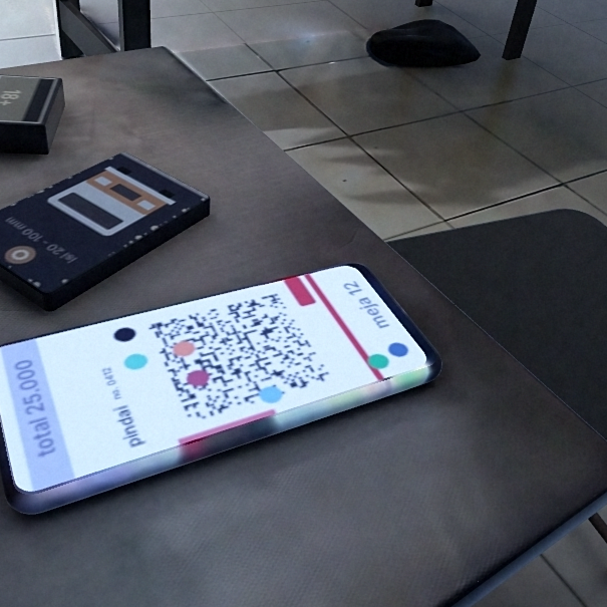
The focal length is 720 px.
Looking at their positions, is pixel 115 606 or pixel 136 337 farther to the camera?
pixel 136 337

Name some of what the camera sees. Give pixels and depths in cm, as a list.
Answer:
- black cigarette pack (16, 115): 36.7 cm

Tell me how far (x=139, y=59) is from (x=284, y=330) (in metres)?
0.272

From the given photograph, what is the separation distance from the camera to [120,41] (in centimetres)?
155.4

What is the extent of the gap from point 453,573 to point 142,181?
0.734ft

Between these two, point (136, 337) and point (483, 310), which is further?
point (483, 310)

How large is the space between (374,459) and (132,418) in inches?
3.27

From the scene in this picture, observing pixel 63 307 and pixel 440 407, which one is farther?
pixel 63 307

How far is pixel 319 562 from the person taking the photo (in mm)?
224

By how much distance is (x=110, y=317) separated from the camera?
0.960ft

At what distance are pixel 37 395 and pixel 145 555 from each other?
0.220ft

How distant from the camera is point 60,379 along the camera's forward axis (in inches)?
10.06

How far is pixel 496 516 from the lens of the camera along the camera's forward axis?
0.241 meters

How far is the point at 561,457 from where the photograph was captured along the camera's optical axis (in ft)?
0.859

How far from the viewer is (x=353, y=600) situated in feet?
0.710

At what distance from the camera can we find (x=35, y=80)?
396mm

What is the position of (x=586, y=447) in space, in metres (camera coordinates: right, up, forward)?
(0.104, -0.053, 0.266)

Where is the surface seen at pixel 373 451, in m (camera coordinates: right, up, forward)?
(0.025, -0.052, 0.256)
